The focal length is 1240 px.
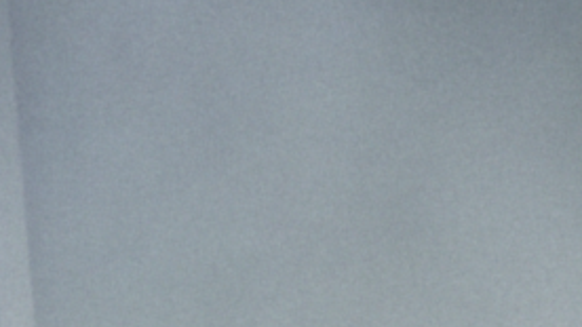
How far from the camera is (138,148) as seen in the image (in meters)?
0.088

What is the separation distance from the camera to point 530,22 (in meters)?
0.082

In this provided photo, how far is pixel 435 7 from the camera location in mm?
83

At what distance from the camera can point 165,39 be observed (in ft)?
0.281

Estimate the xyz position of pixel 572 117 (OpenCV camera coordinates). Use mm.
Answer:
(19, -3, 84)

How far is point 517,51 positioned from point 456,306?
0.77 inches

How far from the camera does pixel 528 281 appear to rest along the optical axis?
0.089 metres

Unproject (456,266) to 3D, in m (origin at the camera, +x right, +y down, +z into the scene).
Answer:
(0.012, 0.007, 0.089)

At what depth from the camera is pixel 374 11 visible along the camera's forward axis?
83 millimetres

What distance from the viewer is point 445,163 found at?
0.086 m

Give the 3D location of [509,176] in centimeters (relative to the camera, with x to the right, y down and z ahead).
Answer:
(1.5, 0.1, 8.6)

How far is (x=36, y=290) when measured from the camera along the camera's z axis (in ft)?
0.305

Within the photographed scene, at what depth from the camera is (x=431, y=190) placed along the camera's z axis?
8.7 centimetres
